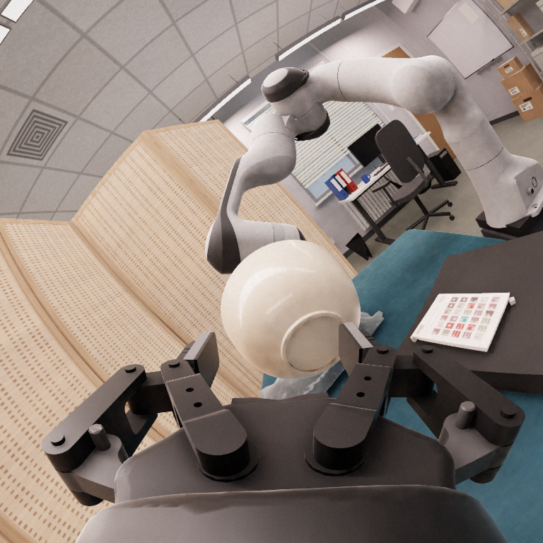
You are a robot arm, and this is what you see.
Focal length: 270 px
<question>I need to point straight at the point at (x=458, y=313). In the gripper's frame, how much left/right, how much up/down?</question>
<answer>27.5 centimetres to the right, then 4.9 centimetres down</answer>
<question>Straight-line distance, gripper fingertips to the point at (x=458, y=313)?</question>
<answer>33.2 centimetres</answer>
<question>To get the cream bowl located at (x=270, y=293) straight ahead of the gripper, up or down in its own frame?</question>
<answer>up</answer>
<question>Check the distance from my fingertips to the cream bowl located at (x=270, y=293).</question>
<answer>3.8 centimetres</answer>
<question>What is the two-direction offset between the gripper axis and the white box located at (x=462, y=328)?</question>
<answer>26.2 centimetres to the right, then 6.1 centimetres down</answer>
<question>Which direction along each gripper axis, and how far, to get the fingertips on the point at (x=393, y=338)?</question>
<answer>24.5 centimetres to the right, then 14.7 centimetres down, then 33.8 centimetres forward</answer>
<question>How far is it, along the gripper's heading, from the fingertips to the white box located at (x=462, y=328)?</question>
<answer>15.1 centimetres</answer>
